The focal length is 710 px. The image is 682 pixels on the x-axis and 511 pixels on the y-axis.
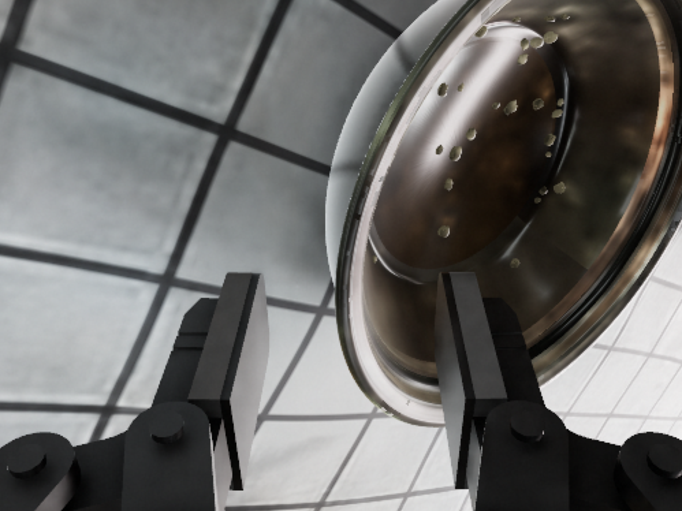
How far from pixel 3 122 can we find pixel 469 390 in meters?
0.096

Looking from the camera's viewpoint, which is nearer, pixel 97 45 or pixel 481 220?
pixel 97 45

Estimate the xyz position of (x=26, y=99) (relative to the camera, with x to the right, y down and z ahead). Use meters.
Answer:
(-0.058, -0.029, 0.132)

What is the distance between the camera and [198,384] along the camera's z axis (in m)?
0.113

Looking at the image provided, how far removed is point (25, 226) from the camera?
0.472 ft

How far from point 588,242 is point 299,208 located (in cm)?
9.8

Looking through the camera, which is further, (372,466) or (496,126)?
(372,466)

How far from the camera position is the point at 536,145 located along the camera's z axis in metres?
0.214

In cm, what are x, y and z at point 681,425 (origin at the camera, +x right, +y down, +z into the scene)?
(21.9, 11.0, 44.8)

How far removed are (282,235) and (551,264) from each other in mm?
93

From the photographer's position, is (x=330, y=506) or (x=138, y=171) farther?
(x=330, y=506)

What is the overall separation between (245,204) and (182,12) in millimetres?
47

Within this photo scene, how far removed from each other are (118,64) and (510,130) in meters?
0.115

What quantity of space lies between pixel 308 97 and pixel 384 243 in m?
0.047

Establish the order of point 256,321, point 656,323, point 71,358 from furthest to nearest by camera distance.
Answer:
point 656,323, point 71,358, point 256,321

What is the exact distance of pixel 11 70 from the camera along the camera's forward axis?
0.422 ft

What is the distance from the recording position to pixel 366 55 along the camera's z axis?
0.173 meters

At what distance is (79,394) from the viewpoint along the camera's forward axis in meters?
0.169

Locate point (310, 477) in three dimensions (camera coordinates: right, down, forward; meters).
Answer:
(-0.010, 0.075, 0.237)

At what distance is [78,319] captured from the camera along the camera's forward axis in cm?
16.0

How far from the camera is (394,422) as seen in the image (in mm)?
252

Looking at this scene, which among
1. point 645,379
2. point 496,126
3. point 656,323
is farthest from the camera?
point 645,379

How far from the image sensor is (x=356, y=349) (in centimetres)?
15.4
